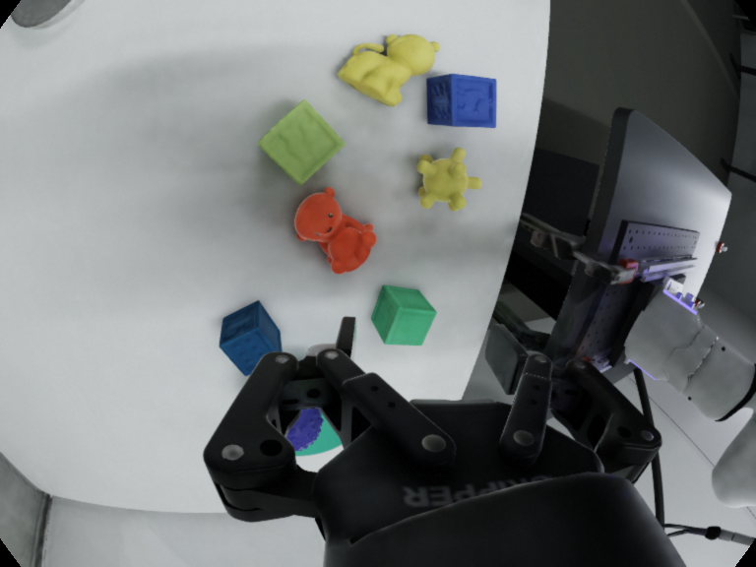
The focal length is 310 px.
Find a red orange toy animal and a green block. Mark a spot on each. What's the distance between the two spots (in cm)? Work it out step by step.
Red orange toy animal: at (320, 209), depth: about 29.0 cm
Green block: at (400, 311), depth: about 35.6 cm
Offset across the image: about 13.0 cm
Depth offset = 35.6 - 29.0 = 6.6 cm
Distance = sqrt(offset across the image^2 + depth offset^2) = sqrt(13.0^2 + 6.6^2) = 14.6 cm
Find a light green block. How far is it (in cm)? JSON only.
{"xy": [300, 141], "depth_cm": 23.6}
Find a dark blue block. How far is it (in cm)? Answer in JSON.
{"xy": [251, 335], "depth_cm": 31.2}
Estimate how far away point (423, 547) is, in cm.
3.3
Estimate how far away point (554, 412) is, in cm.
11.8
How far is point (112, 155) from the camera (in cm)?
21.9
